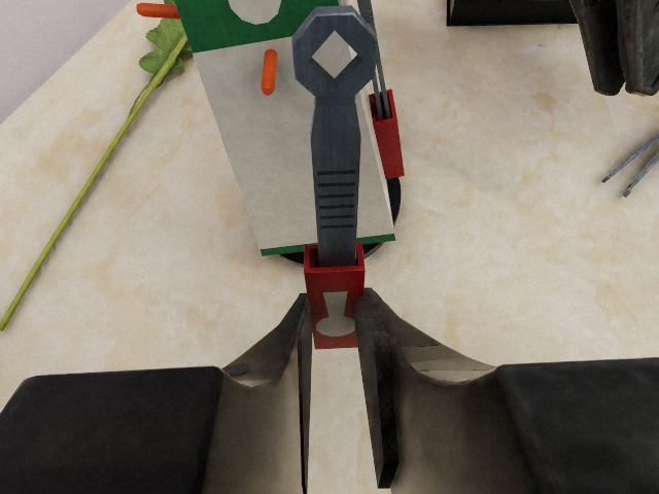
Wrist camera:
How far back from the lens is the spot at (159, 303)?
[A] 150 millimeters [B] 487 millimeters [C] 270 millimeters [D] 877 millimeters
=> [C]
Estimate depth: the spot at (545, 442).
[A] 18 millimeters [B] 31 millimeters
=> [B]
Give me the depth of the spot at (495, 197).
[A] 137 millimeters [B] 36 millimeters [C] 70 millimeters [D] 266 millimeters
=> [D]
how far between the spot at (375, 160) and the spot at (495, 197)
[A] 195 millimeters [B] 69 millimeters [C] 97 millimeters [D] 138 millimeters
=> [D]
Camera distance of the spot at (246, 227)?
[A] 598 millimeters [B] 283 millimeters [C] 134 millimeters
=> [B]
